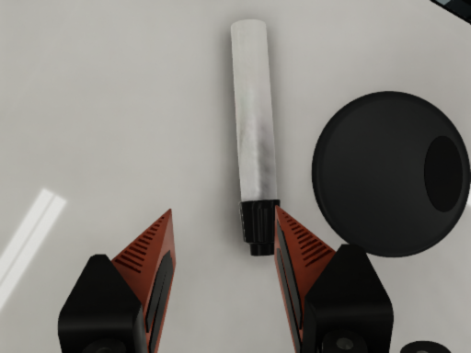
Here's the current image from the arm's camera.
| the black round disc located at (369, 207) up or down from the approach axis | down |
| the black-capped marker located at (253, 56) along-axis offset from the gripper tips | 8 centimeters |
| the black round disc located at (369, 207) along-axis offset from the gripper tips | 6 centimeters |
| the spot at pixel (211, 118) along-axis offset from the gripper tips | 8 centimeters |
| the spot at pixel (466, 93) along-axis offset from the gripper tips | 10 centimeters |
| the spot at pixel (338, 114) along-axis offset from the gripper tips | 9 centimeters |
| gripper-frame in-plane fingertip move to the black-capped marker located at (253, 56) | right: 2 centimeters / up: 6 centimeters |
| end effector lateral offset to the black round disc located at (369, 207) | right: 8 centimeters |
